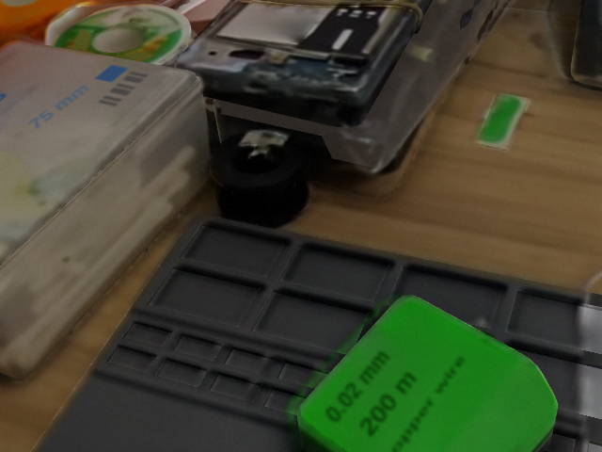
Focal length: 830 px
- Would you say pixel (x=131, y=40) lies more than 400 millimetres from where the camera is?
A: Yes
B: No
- B
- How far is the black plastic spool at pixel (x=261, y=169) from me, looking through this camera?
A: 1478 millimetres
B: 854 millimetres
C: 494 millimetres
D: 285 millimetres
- D
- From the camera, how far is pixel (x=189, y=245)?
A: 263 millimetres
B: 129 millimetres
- A
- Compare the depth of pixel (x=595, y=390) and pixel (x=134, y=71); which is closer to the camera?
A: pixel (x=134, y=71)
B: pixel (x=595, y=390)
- B
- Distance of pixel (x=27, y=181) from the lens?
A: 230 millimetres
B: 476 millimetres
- A
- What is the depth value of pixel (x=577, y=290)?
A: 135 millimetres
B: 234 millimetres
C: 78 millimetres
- B
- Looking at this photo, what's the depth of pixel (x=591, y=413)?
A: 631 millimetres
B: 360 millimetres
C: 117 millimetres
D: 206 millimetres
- D
